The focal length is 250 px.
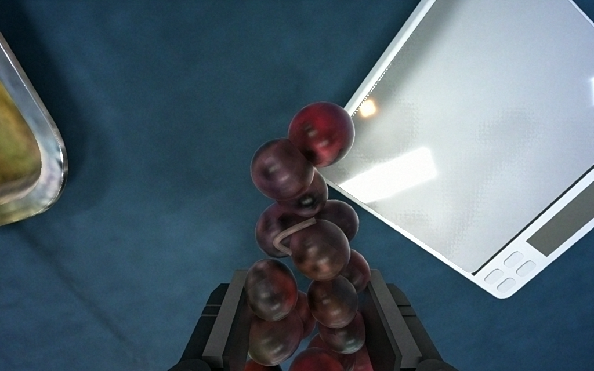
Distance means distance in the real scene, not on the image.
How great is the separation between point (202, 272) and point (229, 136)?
8.2 centimetres

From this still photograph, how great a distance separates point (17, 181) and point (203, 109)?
99 millimetres

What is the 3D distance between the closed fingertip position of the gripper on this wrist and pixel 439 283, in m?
0.095

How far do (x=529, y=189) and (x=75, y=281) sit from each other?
0.242 m

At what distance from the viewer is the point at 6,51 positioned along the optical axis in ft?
0.302

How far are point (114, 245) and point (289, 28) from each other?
0.476 ft

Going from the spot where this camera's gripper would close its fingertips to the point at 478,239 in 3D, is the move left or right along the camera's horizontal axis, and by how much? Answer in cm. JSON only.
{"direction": "right", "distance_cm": 8.0}

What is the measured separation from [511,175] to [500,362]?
143mm

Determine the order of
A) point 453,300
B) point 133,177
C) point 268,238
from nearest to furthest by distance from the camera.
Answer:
point 268,238, point 133,177, point 453,300

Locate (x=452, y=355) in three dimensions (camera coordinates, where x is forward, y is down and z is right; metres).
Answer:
(0.163, 0.112, 0.102)

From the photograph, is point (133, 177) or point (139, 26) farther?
point (133, 177)

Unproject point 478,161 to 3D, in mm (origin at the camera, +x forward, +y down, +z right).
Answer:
(103, -10, 75)

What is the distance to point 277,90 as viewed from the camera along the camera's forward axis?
112 millimetres

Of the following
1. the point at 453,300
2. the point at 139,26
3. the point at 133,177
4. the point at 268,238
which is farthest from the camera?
the point at 453,300

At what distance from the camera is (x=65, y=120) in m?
0.118

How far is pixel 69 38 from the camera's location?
107 mm

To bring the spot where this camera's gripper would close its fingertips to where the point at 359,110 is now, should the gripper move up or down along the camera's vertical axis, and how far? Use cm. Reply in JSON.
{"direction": "up", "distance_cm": 7.2}

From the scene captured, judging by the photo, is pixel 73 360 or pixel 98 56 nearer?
pixel 98 56

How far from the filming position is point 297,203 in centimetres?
7.7

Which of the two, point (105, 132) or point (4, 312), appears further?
point (4, 312)

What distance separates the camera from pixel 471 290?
14.6 cm

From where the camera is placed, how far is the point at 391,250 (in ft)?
0.453

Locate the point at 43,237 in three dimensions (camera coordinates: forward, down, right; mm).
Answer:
(138, 29, -141)

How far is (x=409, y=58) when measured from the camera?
0.298ft

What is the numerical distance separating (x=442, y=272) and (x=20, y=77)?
216mm

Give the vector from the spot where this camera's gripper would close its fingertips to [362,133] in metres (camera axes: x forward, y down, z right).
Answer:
(0.004, -0.064, 0.022)

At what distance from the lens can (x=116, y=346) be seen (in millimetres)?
164
